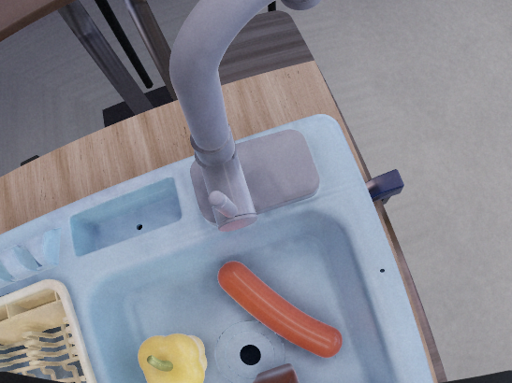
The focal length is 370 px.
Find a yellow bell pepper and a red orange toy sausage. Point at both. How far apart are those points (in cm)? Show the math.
Yellow bell pepper: pixel (178, 369), depth ≈ 24.0 cm
Red orange toy sausage: pixel (305, 328), depth ≈ 27.4 cm
Offset across the image ≈ 9.5 cm
Depth offset = 27.4 - 24.0 = 3.4 cm
Straight-line distance = √(offset across the image² + depth offset²) = √(9.5² + 3.4²) = 10.1 cm
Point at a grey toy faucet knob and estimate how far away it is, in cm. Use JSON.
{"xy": [240, 221], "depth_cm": 21.2}
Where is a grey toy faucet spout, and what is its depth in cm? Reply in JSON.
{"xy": [212, 127], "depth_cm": 17.1}
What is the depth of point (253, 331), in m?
0.30
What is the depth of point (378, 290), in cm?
25.2
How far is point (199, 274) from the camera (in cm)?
30.3
